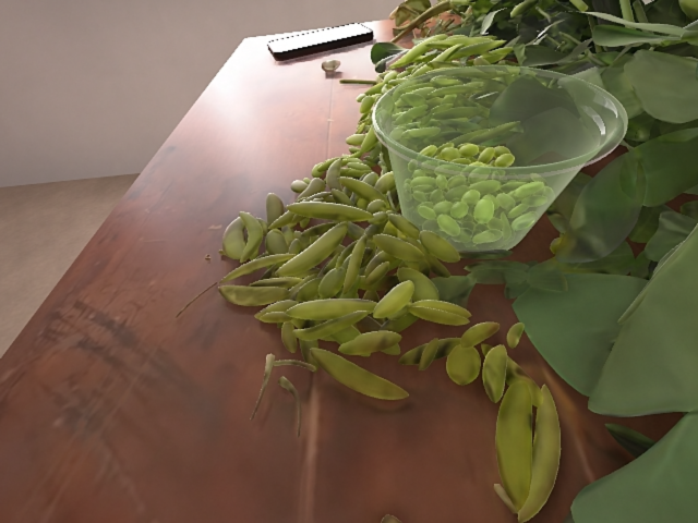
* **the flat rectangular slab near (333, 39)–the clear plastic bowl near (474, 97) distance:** 38.2 cm.
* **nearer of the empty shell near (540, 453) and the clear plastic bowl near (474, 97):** The empty shell.
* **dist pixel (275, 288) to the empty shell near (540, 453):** 14.0 cm.
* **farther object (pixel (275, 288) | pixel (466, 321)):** Pixel (275, 288).
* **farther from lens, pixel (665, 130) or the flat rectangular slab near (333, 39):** The flat rectangular slab near (333, 39).
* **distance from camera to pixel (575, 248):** 16.6 cm.
